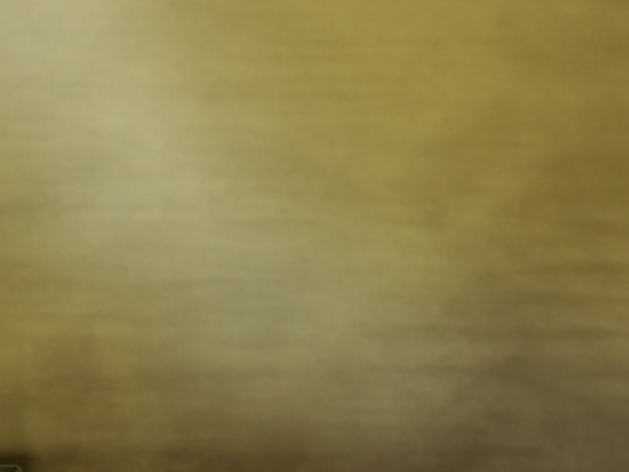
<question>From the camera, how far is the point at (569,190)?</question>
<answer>13.1 centimeters</answer>
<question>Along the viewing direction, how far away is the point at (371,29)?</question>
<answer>12.4 centimeters</answer>
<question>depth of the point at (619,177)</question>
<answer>13.0 centimeters</answer>
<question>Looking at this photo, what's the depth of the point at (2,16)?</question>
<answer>12.5 centimeters</answer>
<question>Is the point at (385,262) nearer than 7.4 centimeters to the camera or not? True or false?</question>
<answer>False</answer>
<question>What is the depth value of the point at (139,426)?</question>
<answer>14.5 centimeters</answer>
